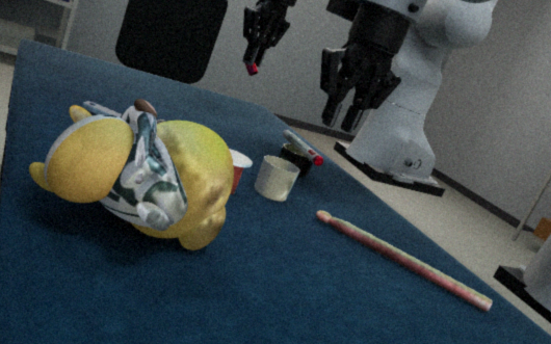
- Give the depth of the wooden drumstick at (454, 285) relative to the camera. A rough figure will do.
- 0.60 meters or so.
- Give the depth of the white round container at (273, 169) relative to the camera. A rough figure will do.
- 0.66 meters or so.
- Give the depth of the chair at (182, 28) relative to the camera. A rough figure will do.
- 2.21 meters or so.
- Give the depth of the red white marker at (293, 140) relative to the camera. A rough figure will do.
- 0.83 meters or so.
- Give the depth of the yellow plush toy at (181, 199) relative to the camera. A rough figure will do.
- 0.41 meters or so.
